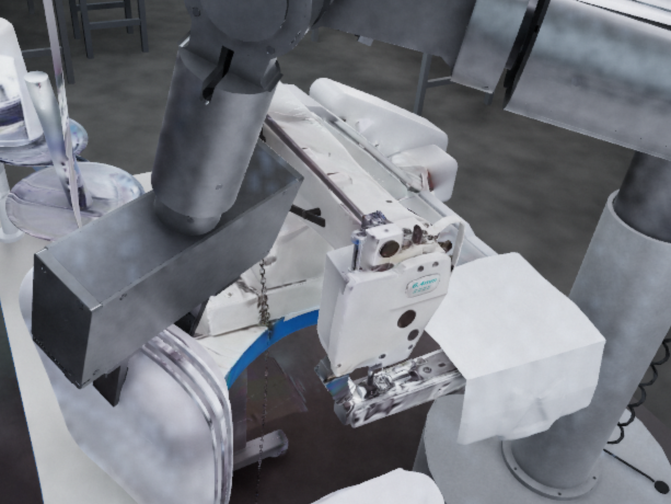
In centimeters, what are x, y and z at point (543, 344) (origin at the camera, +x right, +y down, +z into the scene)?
(26.7, 11.9, 85.8)

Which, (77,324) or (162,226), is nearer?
(77,324)

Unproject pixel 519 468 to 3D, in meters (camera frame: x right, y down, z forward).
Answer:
(0.363, 0.427, 1.323)

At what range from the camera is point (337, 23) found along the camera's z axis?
297 mm

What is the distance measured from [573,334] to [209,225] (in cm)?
66.1

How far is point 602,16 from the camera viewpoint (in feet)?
0.805

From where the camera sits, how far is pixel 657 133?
0.861 ft

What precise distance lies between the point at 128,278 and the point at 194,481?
23.8cm

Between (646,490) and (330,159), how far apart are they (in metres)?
1.011

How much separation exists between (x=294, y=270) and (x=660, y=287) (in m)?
0.538

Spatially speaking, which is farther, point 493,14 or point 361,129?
point 361,129

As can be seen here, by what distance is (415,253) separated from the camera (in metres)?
0.634

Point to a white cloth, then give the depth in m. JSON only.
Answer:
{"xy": [510, 377], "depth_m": 0.825}

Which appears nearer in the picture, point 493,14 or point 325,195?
point 493,14

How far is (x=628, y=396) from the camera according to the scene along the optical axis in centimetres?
114.6

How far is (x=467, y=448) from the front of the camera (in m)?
1.363

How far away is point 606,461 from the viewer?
137.0cm

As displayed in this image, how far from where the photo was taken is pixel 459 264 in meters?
0.996
